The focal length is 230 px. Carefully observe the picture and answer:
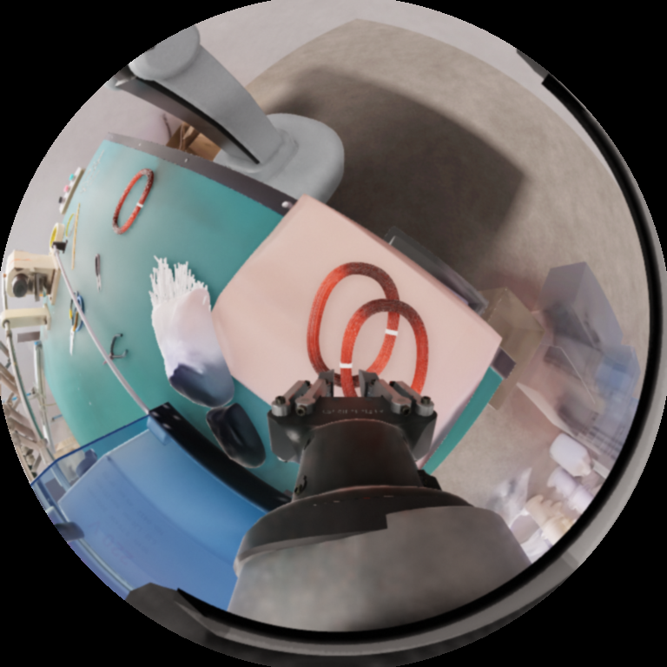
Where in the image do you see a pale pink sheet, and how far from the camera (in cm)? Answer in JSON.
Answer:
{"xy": [302, 257], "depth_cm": 27.2}

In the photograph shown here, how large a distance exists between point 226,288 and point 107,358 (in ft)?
0.919

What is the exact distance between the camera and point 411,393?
0.419ft

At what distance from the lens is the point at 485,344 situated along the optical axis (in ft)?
0.848

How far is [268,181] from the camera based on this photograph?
70.6 centimetres

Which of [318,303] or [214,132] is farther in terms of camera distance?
[214,132]

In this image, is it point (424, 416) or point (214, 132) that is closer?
point (424, 416)

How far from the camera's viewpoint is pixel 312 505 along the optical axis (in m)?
0.038

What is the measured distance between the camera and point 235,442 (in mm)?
273

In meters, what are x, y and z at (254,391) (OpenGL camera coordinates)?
(-0.105, -0.077, -0.295)

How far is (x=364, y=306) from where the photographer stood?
252 millimetres

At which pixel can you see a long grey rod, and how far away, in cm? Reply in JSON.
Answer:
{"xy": [136, 397], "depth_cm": 27.4}

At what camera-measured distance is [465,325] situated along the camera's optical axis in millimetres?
259

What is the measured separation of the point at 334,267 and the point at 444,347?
0.166 m

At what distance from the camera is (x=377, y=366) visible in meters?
0.266

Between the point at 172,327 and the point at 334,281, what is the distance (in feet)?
0.705

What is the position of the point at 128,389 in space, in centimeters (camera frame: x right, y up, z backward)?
(-33.7, -9.2, -27.3)

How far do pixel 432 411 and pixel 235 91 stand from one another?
2.383 ft

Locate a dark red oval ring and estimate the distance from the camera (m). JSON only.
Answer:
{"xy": [421, 375], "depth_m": 0.261}
